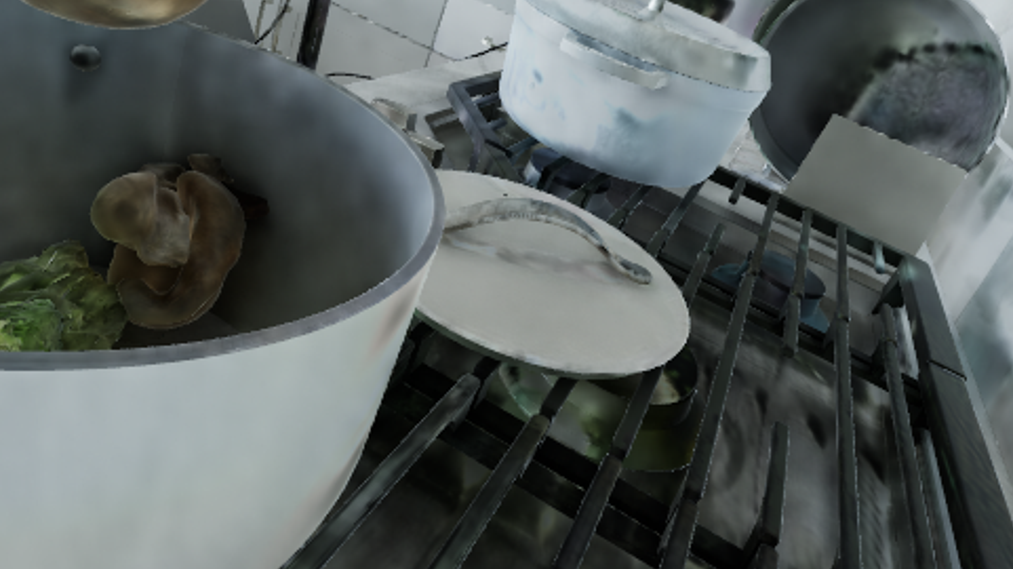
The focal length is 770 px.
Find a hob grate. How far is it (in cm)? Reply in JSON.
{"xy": [974, 508], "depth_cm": 38.8}
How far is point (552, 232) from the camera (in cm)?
47.9
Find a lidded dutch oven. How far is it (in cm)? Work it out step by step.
Location: (677, 114)
Opposite edges: (505, 60), (727, 149)
Apparent size = √((727 - 505)² + (149 - 60)²) = 239 px
True size ≈ 20.8 cm
Distance = focal length × true size / apparent size = 770 × 20.8 / 239 = 67.0 cm
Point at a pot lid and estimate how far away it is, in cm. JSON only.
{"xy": [622, 312], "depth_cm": 41.8}
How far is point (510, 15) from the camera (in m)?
1.868
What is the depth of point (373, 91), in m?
0.782
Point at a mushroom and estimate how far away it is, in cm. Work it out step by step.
Location: (165, 272)
Opposite edges: (149, 164), (216, 299)
Apparent size = √((216 - 149)² + (299 - 164)²) = 151 px
True size ≈ 5.8 cm
Distance = focal length × true size / apparent size = 770 × 5.8 / 151 = 29.6 cm
